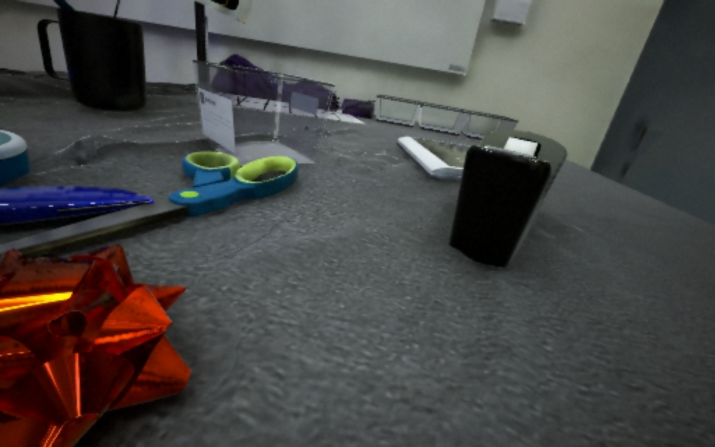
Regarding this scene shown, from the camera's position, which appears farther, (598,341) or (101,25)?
(101,25)

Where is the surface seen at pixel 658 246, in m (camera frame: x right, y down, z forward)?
(0.250, 0.019, 0.281)

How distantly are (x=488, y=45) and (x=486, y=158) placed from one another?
85.7 centimetres

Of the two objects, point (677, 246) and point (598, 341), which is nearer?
point (598, 341)

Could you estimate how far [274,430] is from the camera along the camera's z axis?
89mm

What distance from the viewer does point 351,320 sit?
133mm

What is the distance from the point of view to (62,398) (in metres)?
0.07

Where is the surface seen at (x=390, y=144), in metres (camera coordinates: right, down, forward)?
(0.052, -0.126, 0.541)

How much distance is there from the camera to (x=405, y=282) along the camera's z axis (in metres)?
0.17

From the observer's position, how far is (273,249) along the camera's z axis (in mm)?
165

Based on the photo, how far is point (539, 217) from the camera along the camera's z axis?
30.5cm

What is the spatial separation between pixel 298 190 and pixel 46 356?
0.20 metres

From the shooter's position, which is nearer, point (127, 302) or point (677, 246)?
point (127, 302)

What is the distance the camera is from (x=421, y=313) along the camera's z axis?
145 mm

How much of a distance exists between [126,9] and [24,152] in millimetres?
1002

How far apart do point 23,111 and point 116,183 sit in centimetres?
25.5

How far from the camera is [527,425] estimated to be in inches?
4.04
